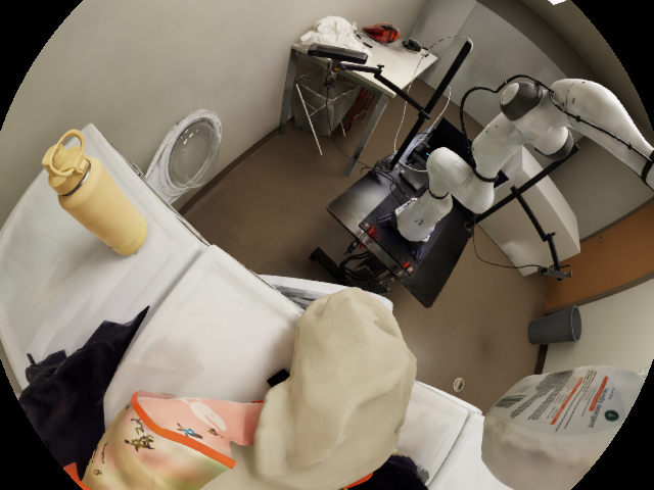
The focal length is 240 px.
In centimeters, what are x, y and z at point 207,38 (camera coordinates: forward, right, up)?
(71.9, -55.9, 97.2)

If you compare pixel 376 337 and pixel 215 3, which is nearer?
pixel 376 337

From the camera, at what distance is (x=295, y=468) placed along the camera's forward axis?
0.16 metres

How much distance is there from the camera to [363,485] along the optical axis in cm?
21.7

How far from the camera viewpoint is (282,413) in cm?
19.7

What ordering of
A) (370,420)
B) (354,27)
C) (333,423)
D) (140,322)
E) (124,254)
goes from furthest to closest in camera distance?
(354,27) > (124,254) > (140,322) > (370,420) > (333,423)

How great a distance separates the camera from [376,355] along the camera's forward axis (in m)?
0.23

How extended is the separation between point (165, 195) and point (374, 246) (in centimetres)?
108.4

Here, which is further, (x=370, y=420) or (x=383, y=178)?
(x=383, y=178)

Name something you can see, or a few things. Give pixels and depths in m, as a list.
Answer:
- open washer door (189, 162): 1.002 m
- yellow water bottle (99, 197): 0.222 m

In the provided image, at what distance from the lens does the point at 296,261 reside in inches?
64.53

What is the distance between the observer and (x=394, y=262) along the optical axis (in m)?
0.92

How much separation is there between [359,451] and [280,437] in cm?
9.1

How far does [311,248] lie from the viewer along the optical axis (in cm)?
170.1

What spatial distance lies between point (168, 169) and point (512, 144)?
4.464 ft

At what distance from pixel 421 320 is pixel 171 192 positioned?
1.90 m

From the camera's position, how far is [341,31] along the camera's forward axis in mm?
1113

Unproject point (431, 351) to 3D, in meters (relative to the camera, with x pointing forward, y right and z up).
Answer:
(1.612, 0.818, -0.834)
